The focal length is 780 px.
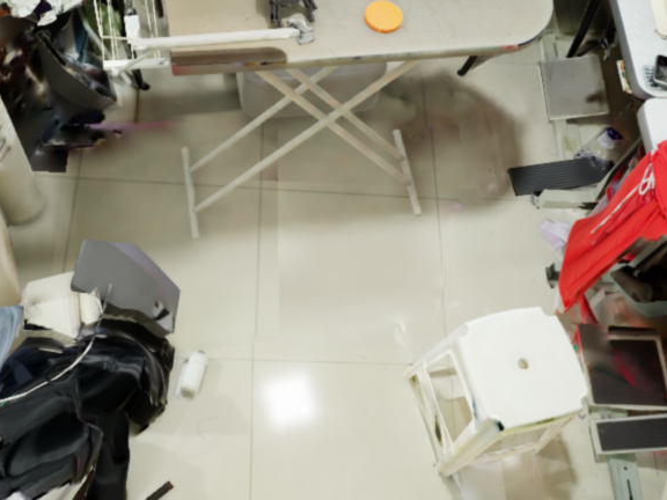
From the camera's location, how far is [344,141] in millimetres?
2731

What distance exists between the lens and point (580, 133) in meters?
2.890

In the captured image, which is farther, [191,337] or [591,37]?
[591,37]

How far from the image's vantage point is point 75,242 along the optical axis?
2.421 meters

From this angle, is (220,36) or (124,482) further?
(124,482)

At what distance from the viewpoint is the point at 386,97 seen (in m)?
2.841

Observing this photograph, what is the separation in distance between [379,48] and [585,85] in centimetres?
135.1

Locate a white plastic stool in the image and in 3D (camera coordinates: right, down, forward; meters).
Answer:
(496, 411), at (0.394, 0.392, 1.922)

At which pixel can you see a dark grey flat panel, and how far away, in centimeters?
[124,260], 210.9 centimeters

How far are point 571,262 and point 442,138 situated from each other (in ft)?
2.371

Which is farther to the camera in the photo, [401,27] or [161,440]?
[161,440]

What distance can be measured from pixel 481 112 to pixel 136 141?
1.235m

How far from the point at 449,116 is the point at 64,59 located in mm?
1338

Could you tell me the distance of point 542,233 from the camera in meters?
2.671

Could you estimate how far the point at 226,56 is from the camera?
1.737m

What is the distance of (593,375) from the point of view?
2.431 meters

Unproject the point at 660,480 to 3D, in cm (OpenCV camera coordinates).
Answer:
(96.1, 68.0, 235.6)

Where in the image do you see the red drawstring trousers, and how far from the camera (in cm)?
(584, 264), 221.6 cm

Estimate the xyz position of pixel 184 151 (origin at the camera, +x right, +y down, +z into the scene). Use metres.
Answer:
(-0.497, -0.331, 2.594)

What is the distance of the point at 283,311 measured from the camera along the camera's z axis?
7.937 feet
